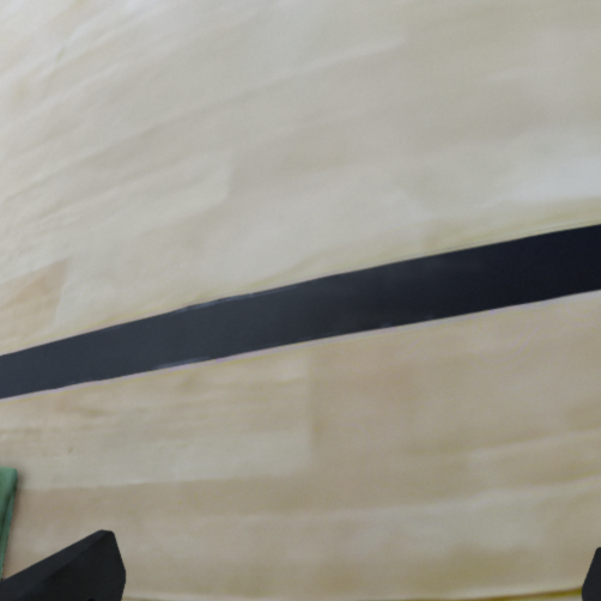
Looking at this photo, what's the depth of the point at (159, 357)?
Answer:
326 mm
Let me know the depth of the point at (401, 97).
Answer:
353 mm
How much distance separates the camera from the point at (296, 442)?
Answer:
262 mm
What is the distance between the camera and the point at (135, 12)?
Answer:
648 mm
